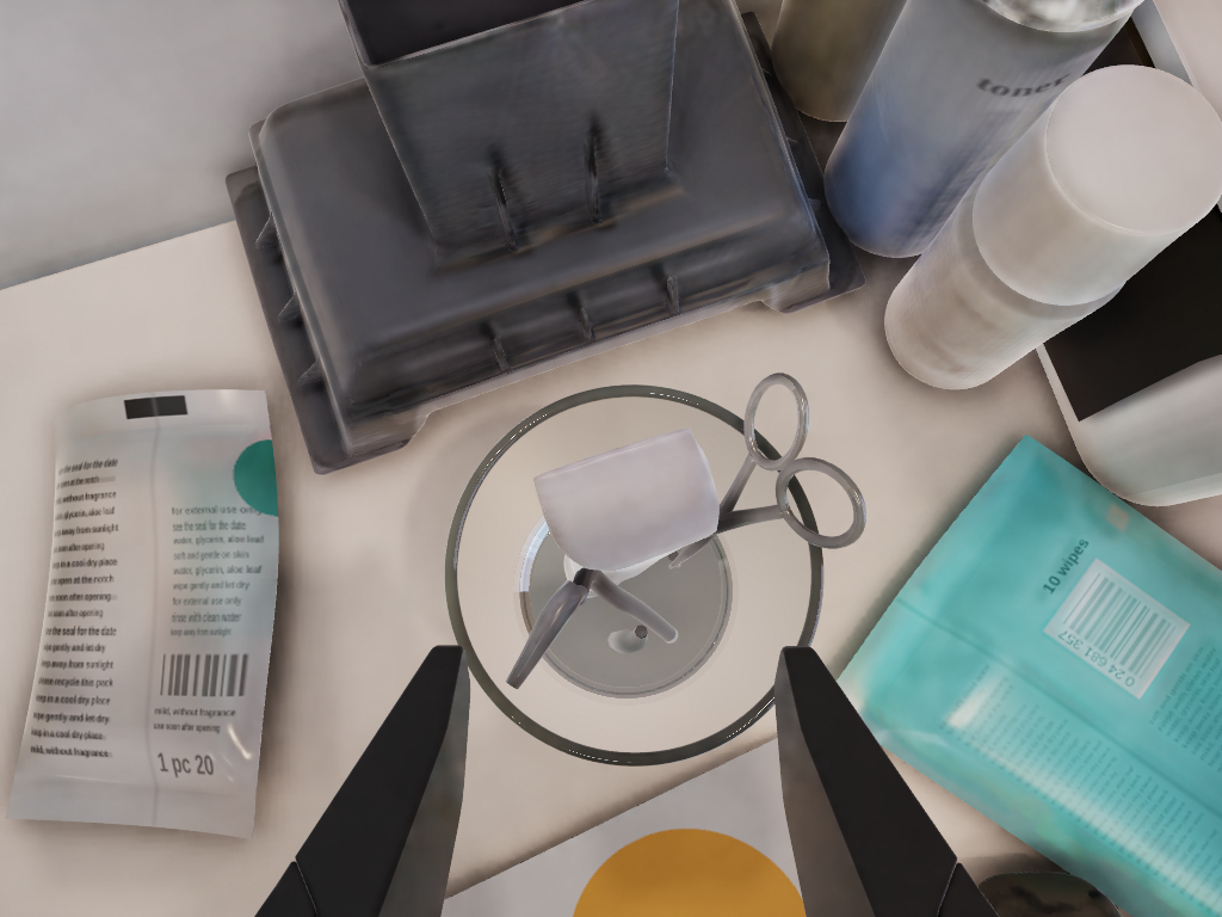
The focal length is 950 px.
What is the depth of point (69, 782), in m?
0.27
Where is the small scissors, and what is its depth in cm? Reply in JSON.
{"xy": [728, 517], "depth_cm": 21.0}
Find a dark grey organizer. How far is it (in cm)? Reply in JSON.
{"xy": [574, 232], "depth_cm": 25.1}
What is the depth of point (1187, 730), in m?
0.27
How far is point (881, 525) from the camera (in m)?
0.29
